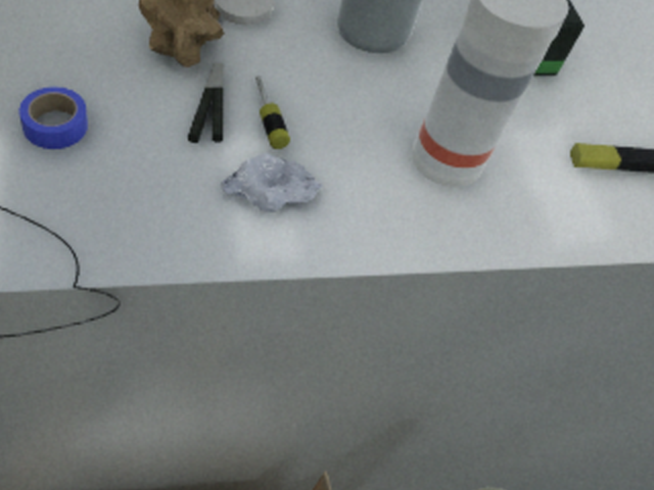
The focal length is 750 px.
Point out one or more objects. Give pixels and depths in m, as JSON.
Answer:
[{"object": "crumpled plastic bag", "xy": [285, 178], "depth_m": 0.744}, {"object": "water bottle", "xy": [389, 13], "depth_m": 0.851}]

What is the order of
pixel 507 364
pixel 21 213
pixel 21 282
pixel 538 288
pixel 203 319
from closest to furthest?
pixel 21 282 < pixel 21 213 < pixel 203 319 < pixel 538 288 < pixel 507 364

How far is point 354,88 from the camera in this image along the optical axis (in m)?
0.855

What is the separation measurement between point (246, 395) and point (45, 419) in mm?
237

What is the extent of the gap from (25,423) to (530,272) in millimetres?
585

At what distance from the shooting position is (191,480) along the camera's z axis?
109.2 cm

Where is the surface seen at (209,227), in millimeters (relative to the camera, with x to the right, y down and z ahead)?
(-112, -17, 703)

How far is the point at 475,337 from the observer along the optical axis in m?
0.853

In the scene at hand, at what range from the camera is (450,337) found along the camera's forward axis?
0.843 metres

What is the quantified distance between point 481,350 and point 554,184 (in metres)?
0.204

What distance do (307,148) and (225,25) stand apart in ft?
0.689

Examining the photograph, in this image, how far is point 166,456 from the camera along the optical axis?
3.266 feet

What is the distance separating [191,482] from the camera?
1100 millimetres

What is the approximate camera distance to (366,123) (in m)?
0.825

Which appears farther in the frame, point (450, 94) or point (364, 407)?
point (364, 407)

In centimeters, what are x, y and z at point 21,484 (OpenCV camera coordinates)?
(-42.7, 33.6, 99.5)

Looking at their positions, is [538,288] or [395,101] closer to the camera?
[538,288]

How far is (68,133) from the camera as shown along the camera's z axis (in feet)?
2.351
